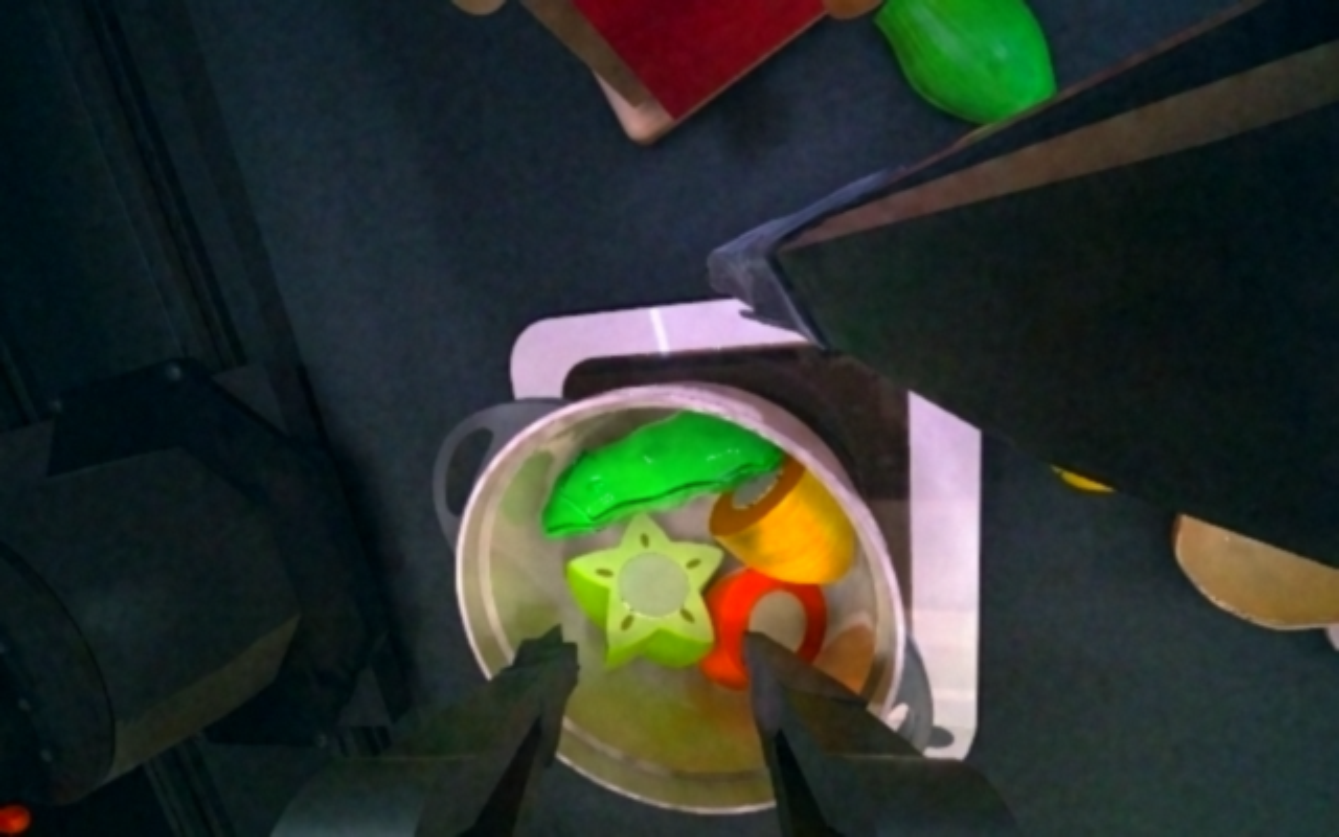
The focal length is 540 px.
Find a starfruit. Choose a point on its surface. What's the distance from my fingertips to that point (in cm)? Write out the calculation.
Where the fingertips would meet: pixel (659, 648), depth ≈ 14.8 cm
Starfruit: pixel (616, 582), depth ≈ 16.3 cm
Ahead = object depth - fingertip depth = 16.3 - 14.8 = 1.5 cm
Right of the fingertips ≈ -1.3 cm
Down from the fingertips ≈ -1.3 cm
Straight-line distance = √(ahead² + right² + down²) = √(1.5² + (-1.3)² + (-1.3)²) = 2.4 cm
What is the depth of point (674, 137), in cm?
19.6
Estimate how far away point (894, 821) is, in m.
0.071
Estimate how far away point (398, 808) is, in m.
0.073
